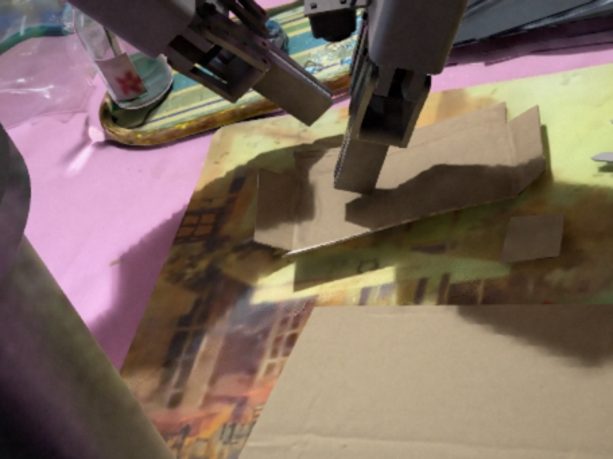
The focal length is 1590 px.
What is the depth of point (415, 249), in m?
0.903
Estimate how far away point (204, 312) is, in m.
0.938
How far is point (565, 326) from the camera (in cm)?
81.1
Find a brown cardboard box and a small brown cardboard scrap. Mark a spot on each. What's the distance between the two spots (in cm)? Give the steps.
Brown cardboard box: pixel (469, 160), depth ≈ 93.2 cm
Small brown cardboard scrap: pixel (532, 238), depth ≈ 86.7 cm
Offset in the image plane ≈ 5.3 cm
Depth offset = 93.2 - 86.7 = 6.5 cm
Total distance = √(offset in the image plane² + depth offset²) = √(5.3² + 6.5²) = 8.4 cm
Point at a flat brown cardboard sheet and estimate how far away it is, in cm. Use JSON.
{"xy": [445, 403], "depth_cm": 80.6}
